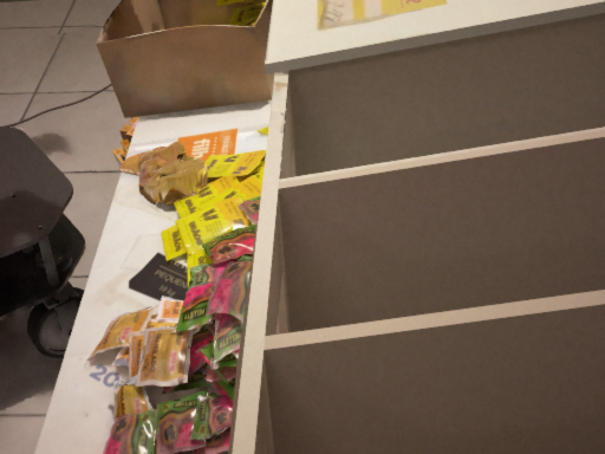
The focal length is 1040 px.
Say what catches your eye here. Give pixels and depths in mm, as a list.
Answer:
- yellow packet [205, 231]: 1501 mm
- brown cloth [176, 172]: 1607 mm

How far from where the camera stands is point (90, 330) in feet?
4.622

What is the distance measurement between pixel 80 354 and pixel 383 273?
54.2 centimetres

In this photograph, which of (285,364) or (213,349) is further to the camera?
(213,349)

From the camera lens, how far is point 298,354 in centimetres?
77.7

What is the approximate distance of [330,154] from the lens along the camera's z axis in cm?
118.4

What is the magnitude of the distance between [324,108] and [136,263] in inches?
19.08

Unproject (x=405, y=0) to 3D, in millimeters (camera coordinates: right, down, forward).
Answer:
(114, -249, 1149)

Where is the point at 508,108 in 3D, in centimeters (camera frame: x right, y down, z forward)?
(22.5, -13.0, 114.0)

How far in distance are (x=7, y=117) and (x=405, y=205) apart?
2.485 meters

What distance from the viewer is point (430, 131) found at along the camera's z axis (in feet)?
3.811

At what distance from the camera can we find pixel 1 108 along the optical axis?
3249 mm

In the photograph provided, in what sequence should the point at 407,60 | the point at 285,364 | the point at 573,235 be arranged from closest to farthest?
1. the point at 285,364
2. the point at 573,235
3. the point at 407,60

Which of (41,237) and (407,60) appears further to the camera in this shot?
(41,237)

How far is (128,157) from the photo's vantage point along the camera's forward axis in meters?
1.729

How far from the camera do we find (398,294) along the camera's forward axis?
101.2 centimetres

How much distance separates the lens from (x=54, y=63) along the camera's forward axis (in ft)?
11.390

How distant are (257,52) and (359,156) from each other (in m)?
0.614
